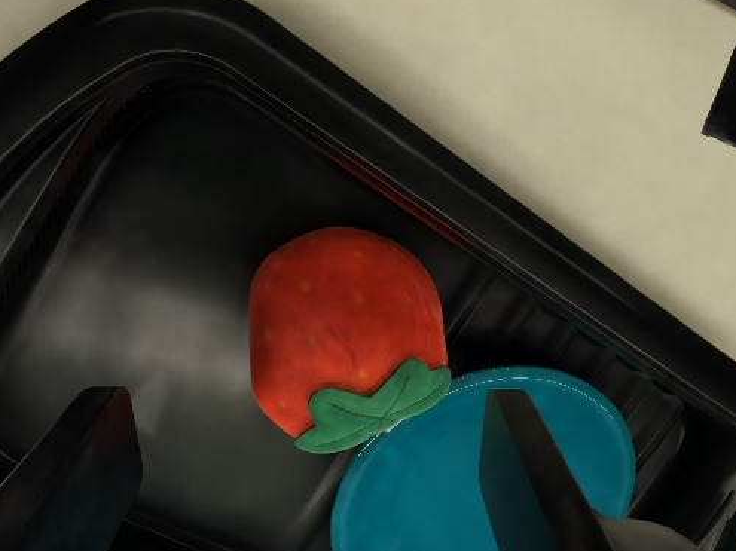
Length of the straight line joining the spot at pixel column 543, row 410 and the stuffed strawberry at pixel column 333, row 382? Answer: The estimated distance from the stuffed strawberry at pixel column 333, row 382 to the spot at pixel column 543, row 410 is 80mm.
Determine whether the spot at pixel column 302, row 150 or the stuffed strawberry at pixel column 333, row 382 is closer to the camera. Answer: Checking the spot at pixel column 302, row 150 against the stuffed strawberry at pixel column 333, row 382, the one with less depth is the stuffed strawberry at pixel column 333, row 382.
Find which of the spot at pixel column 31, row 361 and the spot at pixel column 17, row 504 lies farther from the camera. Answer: Of the spot at pixel column 31, row 361 and the spot at pixel column 17, row 504, the more remote from the camera is the spot at pixel column 31, row 361.
